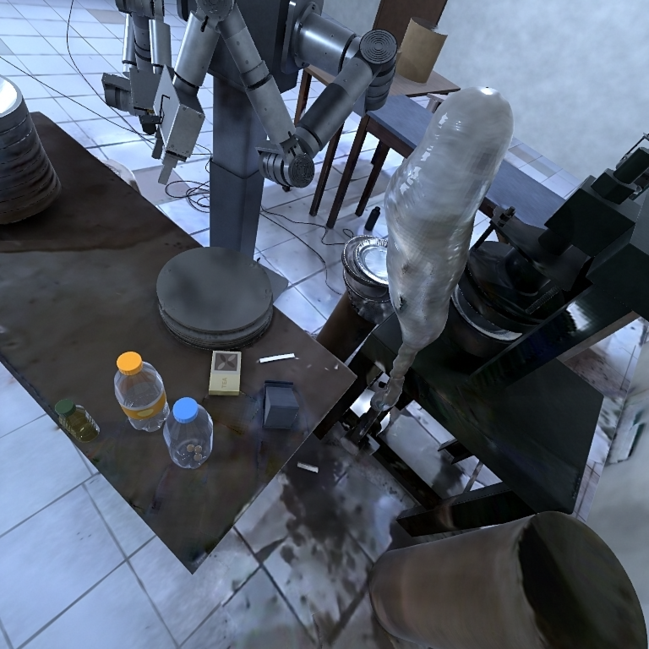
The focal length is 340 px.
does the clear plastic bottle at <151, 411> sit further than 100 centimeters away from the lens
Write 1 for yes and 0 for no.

0

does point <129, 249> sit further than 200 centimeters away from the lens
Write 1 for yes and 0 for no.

0

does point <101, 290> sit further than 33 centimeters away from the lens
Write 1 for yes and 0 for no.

1

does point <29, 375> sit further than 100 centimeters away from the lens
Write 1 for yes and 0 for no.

0

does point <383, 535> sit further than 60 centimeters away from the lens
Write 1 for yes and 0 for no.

1

